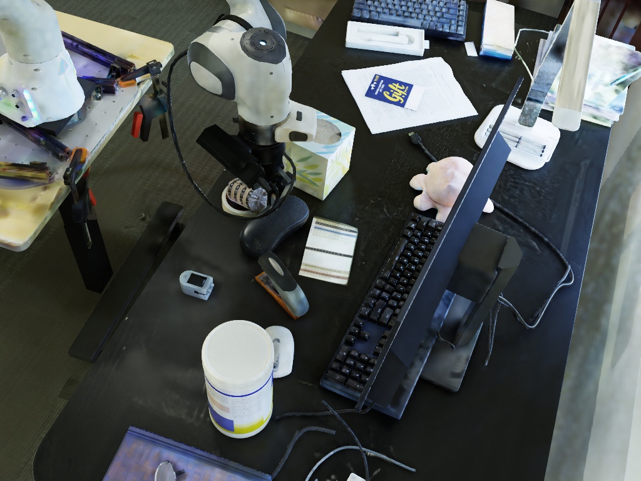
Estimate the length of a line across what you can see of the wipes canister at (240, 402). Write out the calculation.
Physical size ~ 10.1 cm
Endpoints: (209, 406), (272, 400)
Apparent size = sqrt((272 - 209)**2 + (406 - 400)**2) = 63 px
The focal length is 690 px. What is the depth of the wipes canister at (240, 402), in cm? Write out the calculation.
Distance = focal length * physical size / apparent size = 690 * 10.1 / 63 = 110.6 cm
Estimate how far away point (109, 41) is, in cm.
172.5
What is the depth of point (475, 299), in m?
1.15
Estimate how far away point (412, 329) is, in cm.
100.7
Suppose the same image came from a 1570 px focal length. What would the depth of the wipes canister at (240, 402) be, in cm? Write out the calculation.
Distance = focal length * physical size / apparent size = 1570 * 10.1 / 63 = 251.7 cm
